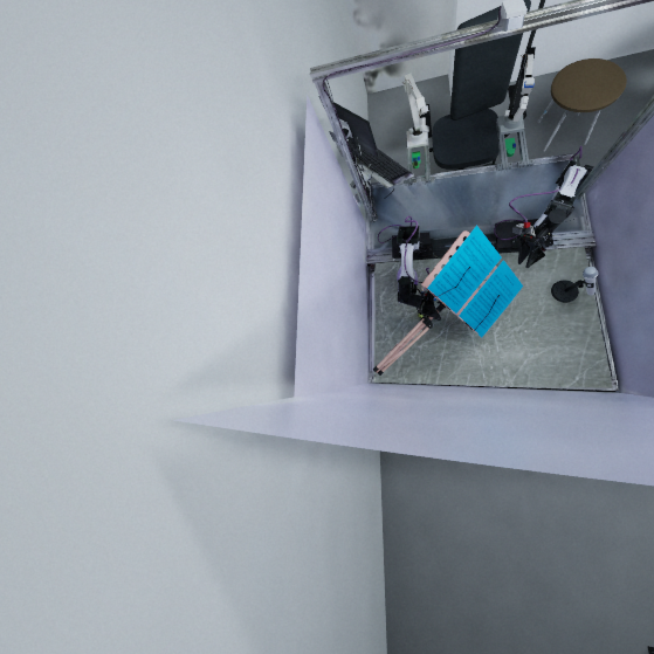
Query: I'd like the distance from the camera to point 594,305. Report lengths in cm.
Result: Approx. 117.2cm.
Query: I'd like the distance from the camera to point 205,550. Report lengths in cm.
Result: Approx. 59.8cm.
Query: I'd like the distance from the camera to point 594,468. Report lengths in cm.
Result: Approx. 26.8cm.
Query: I'd like the distance from the camera to point 568,8. Report lengths in cm.
Result: Approx. 53.7cm.
Query: I'd like the distance from the camera to point 155,136. Report lengths in cm.
Result: Approx. 48.8cm.
Query: I'd like the distance from the camera to point 653,224. Report lengths in cm.
Result: Approx. 84.5cm.
